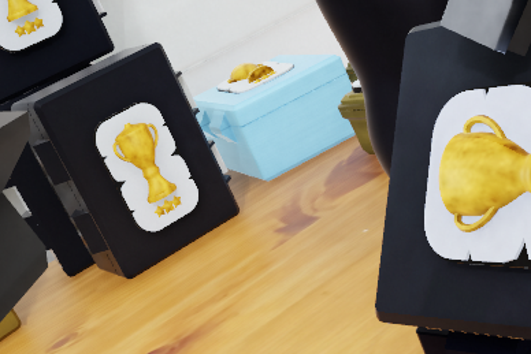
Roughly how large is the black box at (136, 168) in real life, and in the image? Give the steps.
Actual span ≈ 12.3 cm
Endpoints: (83, 68), (180, 249)
Apparent span = sqrt((180 - 83)^2 + (249 - 68)^2) = 205 px
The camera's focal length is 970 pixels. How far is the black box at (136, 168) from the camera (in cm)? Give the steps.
Distance from the camera = focal length * actual span / apparent span = 970 * 12.3 / 205 = 58.2 cm
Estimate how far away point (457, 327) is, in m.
0.263
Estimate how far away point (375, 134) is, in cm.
48.2
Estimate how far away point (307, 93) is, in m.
0.670
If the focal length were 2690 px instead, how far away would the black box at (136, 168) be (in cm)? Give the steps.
Distance from the camera = focal length * actual span / apparent span = 2690 * 12.3 / 205 = 161.4 cm
